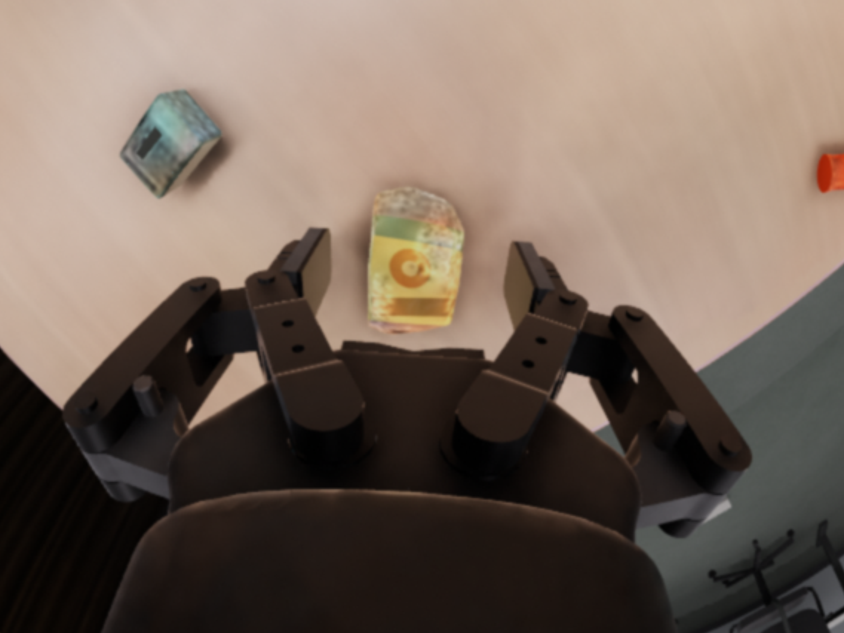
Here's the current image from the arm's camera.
<question>what is distance of the small yellow wrapped candy at [430, 236] to the camera
Use m.</question>
<answer>About 0.161 m</answer>
<question>Determine whether the small yellow wrapped candy at [430, 236] is narrower than 0.088 m.</question>
<answer>Yes</answer>
